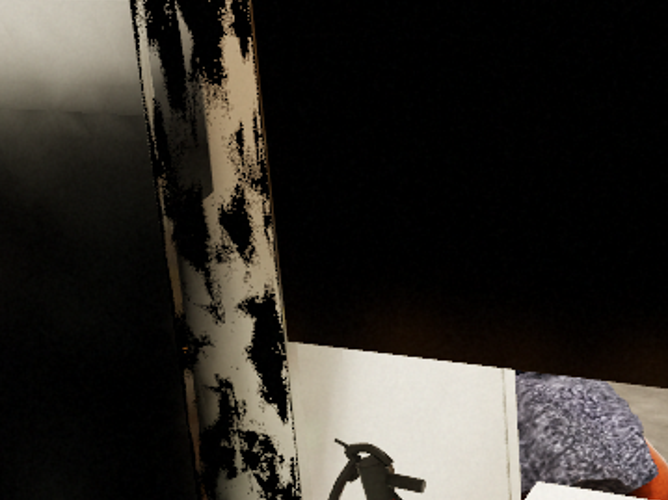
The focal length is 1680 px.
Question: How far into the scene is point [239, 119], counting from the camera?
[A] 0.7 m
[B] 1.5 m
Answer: B

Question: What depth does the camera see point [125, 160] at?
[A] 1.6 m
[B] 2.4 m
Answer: A

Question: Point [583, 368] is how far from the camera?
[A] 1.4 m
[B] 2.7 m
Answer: A

